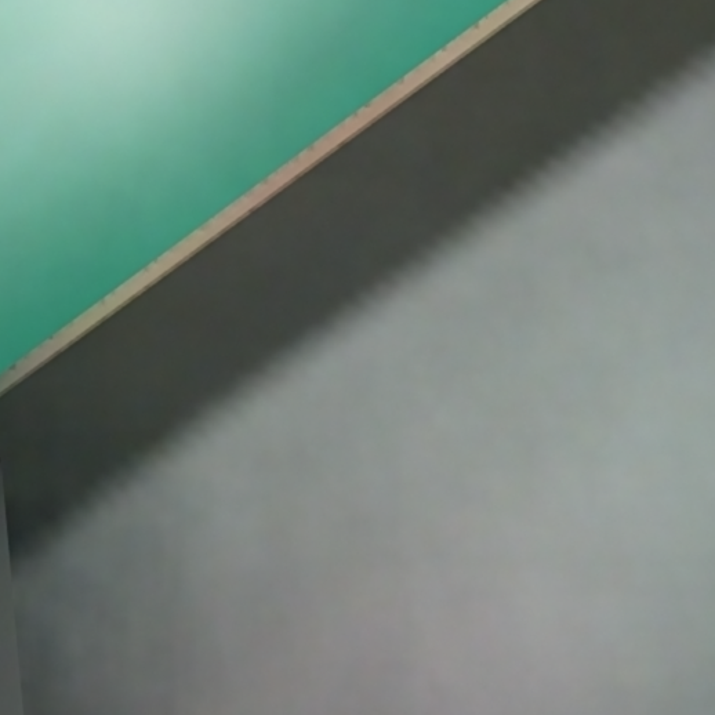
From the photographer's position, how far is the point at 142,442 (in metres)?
0.951

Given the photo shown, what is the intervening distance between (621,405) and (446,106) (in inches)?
10.25

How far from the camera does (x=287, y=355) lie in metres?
0.953

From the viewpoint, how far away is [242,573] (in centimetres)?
97.6

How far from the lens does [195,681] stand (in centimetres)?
98.6

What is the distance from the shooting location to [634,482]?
0.998 m

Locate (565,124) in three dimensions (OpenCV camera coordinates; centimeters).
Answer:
(14.8, -16.6, 94.8)

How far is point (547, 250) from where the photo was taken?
962 millimetres

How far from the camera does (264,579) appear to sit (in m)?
0.979

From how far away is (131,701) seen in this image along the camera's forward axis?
98.3cm

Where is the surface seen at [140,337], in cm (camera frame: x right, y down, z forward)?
(-16.2, -1.4, 93.9)

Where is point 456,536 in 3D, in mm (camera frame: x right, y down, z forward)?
(76, 140, 989)

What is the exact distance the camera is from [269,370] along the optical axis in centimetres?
95.3
